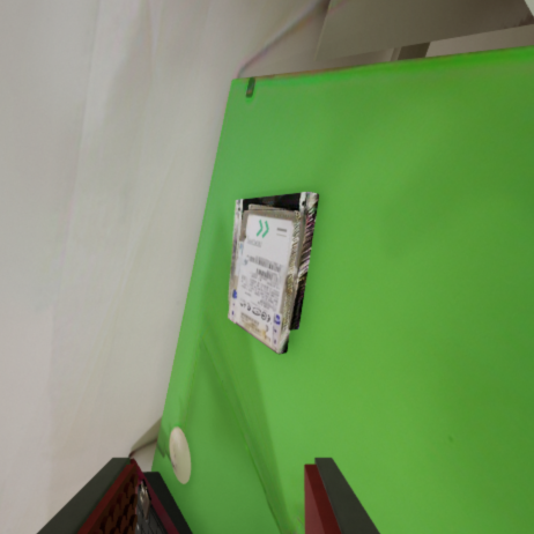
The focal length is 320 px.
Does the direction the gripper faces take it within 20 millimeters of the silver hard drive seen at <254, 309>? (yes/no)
No.
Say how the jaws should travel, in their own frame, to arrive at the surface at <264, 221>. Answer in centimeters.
Right by 1.6 centimeters, up by 10.7 centimeters and forward by 14.7 centimeters.
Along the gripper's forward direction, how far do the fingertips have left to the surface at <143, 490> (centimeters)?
Approx. 26.1 centimeters.
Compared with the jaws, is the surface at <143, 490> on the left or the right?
Left.
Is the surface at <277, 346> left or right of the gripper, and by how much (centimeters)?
Right by 2.5 centimeters.
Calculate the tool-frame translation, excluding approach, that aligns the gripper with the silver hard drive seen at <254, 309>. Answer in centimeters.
Right by 0.9 centimeters and up by 4.2 centimeters.
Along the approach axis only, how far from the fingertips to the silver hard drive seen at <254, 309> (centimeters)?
Approx. 15.8 centimeters.
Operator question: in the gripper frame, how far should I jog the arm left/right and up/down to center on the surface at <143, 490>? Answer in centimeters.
Left by 10.7 centimeters and down by 15.5 centimeters.
